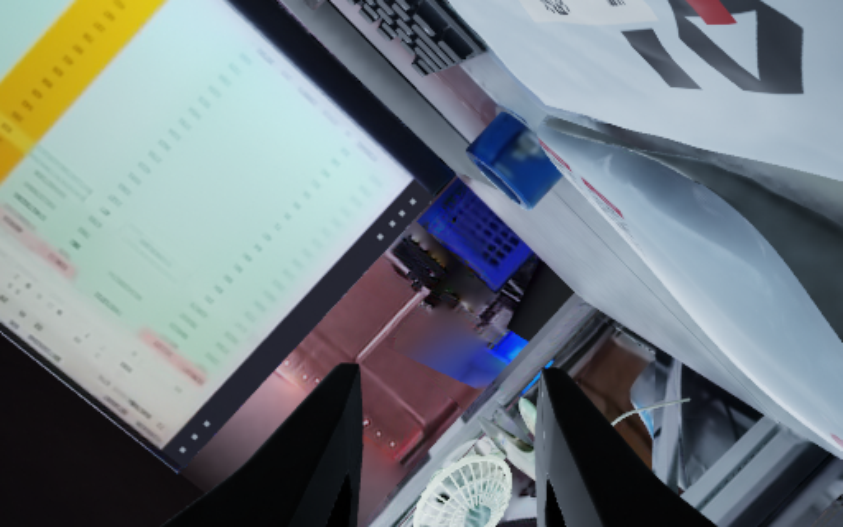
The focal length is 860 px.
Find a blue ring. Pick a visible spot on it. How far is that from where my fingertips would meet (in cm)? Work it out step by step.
Where the fingertips would meet: pixel (449, 399), depth ≈ 12.0 cm
Blue ring: pixel (521, 160), depth ≈ 69.0 cm
Forward = object depth - fingertip depth = 69.0 - 12.0 = 57.0 cm
Right of the fingertips ≈ 7.6 cm
Down from the fingertips ≈ -10.1 cm
Total distance = sqrt(forward^2 + right^2 + down^2) = sqrt(57.0^2 + 7.6^2 + (-10.1)^2) = 58.4 cm
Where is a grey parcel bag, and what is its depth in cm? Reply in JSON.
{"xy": [756, 247], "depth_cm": 37.2}
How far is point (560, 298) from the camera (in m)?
1.784
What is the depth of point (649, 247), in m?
0.449
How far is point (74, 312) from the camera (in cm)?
66.9
